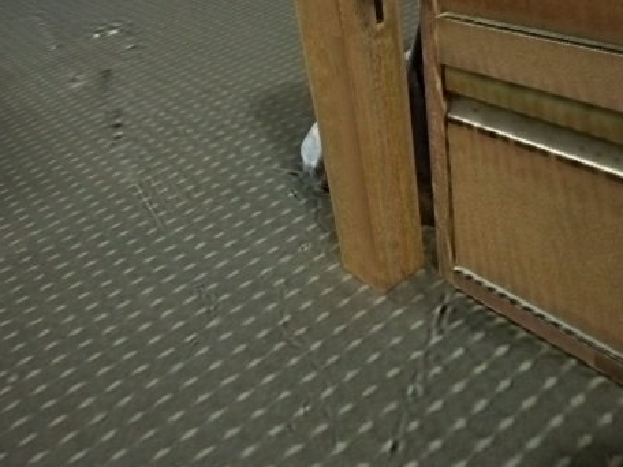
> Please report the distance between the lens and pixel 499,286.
Around 0.600 metres.
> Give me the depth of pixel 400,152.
Around 0.592 metres.
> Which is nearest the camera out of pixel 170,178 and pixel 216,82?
Pixel 170,178.
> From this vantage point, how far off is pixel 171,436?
Around 0.569 metres.
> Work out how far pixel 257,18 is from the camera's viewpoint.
Around 1.431 metres.
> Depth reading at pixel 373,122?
Around 0.556 metres.
